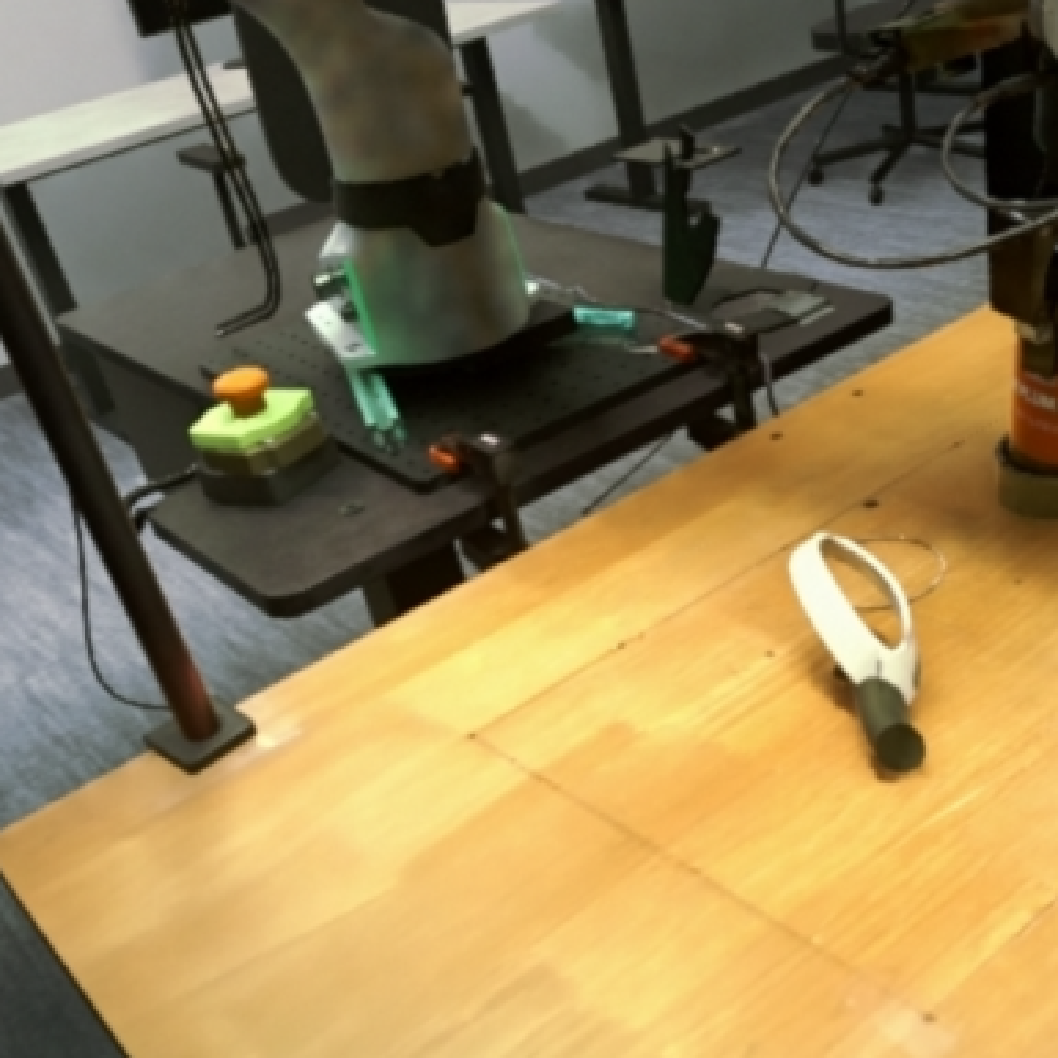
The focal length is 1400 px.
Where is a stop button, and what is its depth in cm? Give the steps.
Location: (265, 452)
Edges: (219, 379), (288, 500)
Span in pixels = sqrt((288 - 219)^2 + (500 - 379)^2) = 139 px
True span: about 10.2 cm
Distance from the camera = focal length * true span / span in pixels = 1400 * 10.2 / 139 = 102.7 cm
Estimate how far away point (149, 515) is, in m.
1.096
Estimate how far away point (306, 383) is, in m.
1.250
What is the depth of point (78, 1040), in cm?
184.1
